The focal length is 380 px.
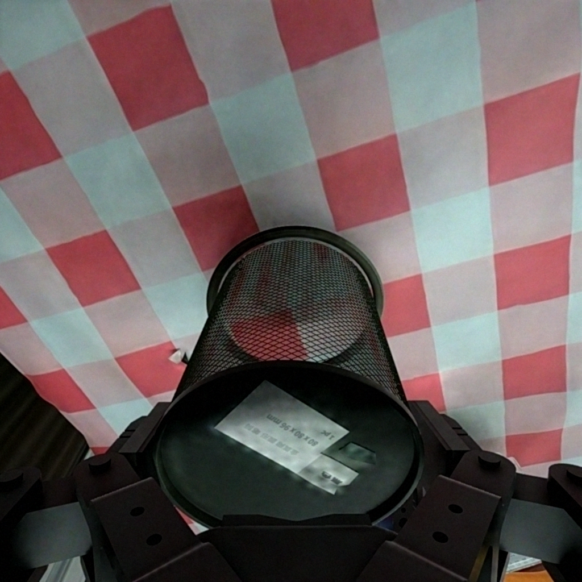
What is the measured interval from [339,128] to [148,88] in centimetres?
9.1

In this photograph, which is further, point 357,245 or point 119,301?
point 119,301

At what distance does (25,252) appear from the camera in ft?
0.717

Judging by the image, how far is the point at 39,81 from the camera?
176 millimetres

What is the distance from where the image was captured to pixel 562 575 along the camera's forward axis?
0.086 m

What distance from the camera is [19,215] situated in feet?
0.683

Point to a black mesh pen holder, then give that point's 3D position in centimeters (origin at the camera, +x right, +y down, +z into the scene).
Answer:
[282, 343], at (-0.2, 1.5, 10.6)

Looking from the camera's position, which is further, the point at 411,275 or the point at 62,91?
the point at 411,275

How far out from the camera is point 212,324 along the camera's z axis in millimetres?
135

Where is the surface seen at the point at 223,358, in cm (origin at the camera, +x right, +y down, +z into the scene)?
(-1.9, 1.9, 10.7)

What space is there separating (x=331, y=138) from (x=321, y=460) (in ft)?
0.476

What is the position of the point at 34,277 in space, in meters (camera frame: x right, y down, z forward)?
(-0.152, -0.008, 0.227)

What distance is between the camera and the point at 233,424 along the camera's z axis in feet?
0.362

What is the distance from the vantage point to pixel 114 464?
96 millimetres

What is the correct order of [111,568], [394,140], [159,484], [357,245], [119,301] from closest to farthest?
1. [111,568]
2. [159,484]
3. [394,140]
4. [357,245]
5. [119,301]

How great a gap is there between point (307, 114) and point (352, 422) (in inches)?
5.58

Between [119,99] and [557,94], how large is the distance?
0.202 metres

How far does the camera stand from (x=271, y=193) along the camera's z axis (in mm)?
202
